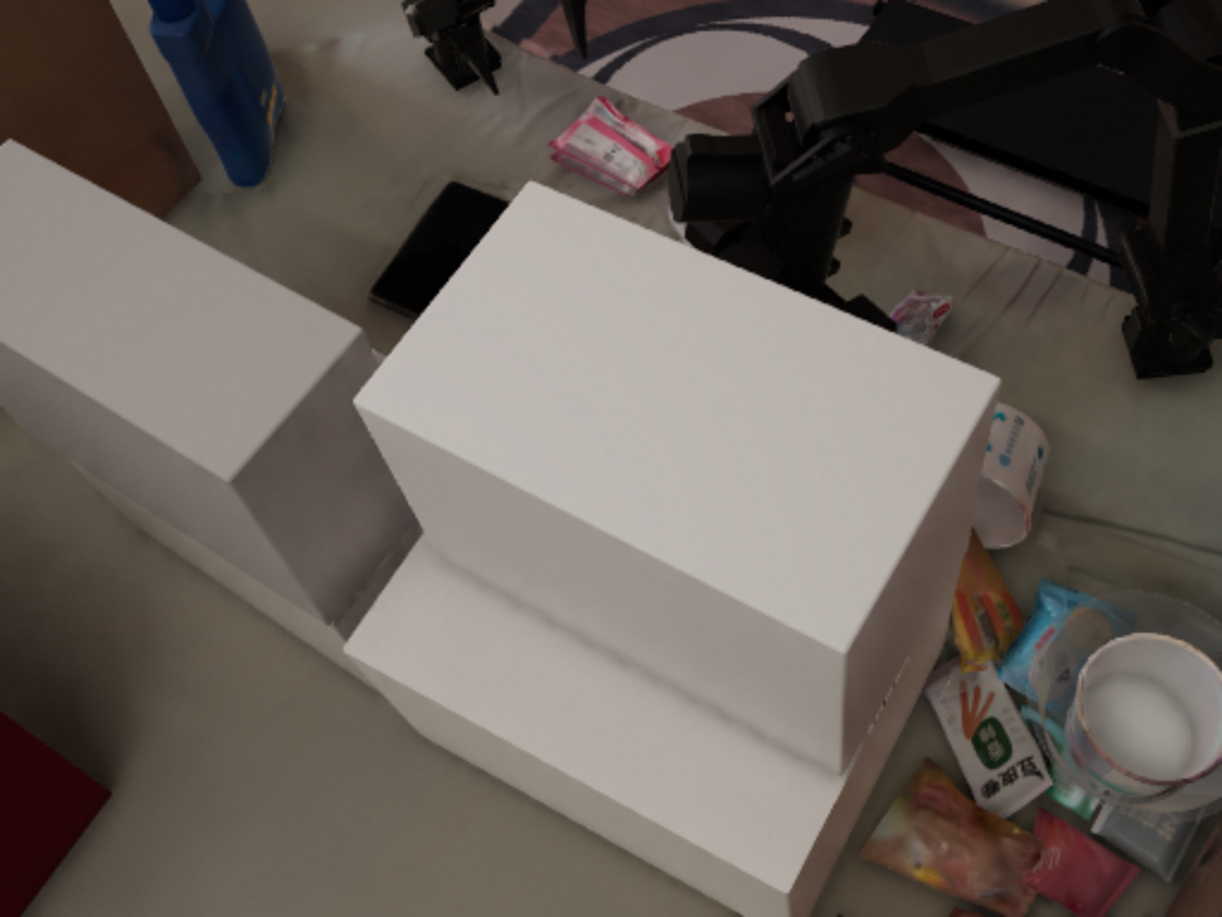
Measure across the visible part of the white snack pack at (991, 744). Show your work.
True size ≈ 12.8 cm
Edges: (950, 660), (1023, 807)
Size in pixels = √((1023 - 950)² + (807 - 660)²) = 164 px
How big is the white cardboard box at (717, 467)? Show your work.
True size ≈ 36.4 cm
Edges: (427, 309), (944, 592)
Size in pixels = √((944 - 427)² + (592 - 309)²) = 589 px
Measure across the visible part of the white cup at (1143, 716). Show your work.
True size ≈ 12.0 cm
Edges: (1143, 633), (1143, 797)
Size in pixels = 797 - 633 = 164 px
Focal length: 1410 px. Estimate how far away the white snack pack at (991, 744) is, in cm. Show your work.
Depth = focal length × true size / size in pixels = 1410 × 12.8 / 164 = 110.0 cm
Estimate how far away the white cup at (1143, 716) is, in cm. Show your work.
Depth = focal length × true size / size in pixels = 1410 × 12.0 / 164 = 103.2 cm
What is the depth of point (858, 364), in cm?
79.8
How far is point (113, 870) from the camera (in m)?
1.146
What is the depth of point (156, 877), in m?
1.139
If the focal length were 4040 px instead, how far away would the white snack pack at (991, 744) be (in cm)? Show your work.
Depth = focal length × true size / size in pixels = 4040 × 12.8 / 164 = 315.3 cm
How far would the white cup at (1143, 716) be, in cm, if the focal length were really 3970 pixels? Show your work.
Depth = focal length × true size / size in pixels = 3970 × 12.0 / 164 = 290.5 cm
